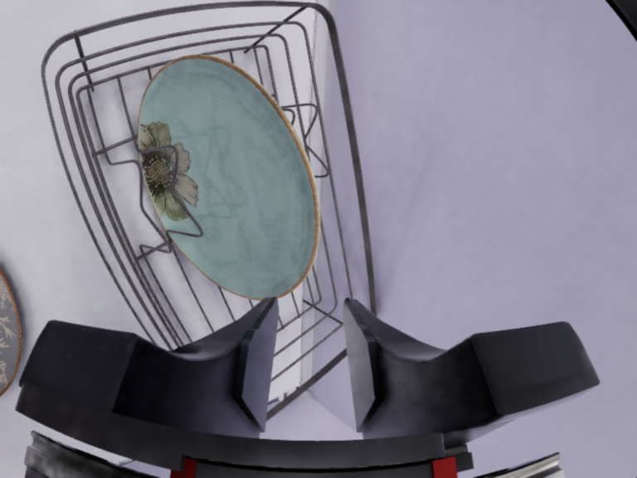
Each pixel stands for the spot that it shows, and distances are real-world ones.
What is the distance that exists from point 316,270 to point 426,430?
45.0 centimetres

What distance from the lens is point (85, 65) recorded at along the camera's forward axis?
16.0cm

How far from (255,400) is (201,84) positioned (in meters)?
0.195

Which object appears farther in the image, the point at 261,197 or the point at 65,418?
the point at 261,197

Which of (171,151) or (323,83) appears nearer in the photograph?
(171,151)

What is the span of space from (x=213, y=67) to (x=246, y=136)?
51mm

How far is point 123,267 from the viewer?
211 millimetres

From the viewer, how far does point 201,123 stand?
20.7 centimetres

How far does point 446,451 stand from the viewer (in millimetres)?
64

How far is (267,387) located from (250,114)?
15.4 centimetres

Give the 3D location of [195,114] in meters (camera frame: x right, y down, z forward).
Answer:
(-0.092, -0.093, 0.206)

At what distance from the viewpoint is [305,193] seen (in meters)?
0.182

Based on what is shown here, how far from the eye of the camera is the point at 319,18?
0.373 metres

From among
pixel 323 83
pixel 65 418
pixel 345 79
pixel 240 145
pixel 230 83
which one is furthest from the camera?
pixel 323 83

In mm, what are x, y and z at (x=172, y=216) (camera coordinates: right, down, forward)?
(-145, -23, 282)

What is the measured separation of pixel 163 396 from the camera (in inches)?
1.58

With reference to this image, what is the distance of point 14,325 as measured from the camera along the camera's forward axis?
0.185m

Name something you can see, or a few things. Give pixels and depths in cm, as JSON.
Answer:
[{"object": "black wire dish rack", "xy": [267, 3], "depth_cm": 19.7}]
